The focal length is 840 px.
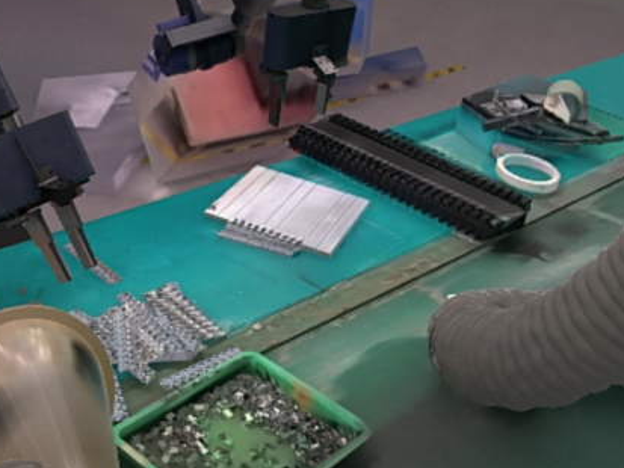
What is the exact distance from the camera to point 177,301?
101.5 centimetres

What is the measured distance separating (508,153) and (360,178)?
30.2 centimetres

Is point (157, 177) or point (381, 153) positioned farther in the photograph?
point (157, 177)

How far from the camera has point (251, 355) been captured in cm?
93.5

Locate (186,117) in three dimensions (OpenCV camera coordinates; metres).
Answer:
(-0.399, -0.373, 2.640)

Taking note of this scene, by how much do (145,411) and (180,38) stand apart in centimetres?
70.5

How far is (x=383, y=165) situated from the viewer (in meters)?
1.34

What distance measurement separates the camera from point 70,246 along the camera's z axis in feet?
3.60

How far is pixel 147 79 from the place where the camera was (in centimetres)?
276.4

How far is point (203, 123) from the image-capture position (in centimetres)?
266.4

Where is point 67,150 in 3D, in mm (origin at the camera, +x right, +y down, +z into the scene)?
(-283, -97, 946)

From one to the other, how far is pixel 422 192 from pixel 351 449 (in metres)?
0.54

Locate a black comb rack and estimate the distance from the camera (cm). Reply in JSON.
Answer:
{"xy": [384, 168], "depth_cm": 132.6}

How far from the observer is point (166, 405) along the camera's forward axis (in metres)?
0.85

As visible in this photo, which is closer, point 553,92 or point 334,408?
point 334,408

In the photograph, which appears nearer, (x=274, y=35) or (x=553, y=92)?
(x=274, y=35)

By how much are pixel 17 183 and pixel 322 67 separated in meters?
0.52

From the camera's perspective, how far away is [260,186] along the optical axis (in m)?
1.30
